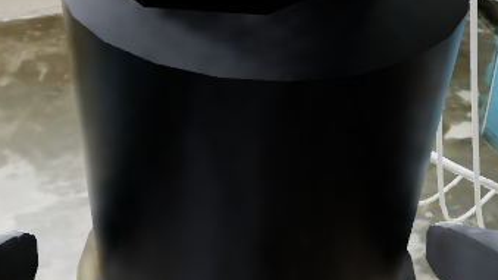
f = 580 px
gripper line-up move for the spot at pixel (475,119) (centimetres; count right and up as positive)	(6, 3)
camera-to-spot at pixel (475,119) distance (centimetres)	13
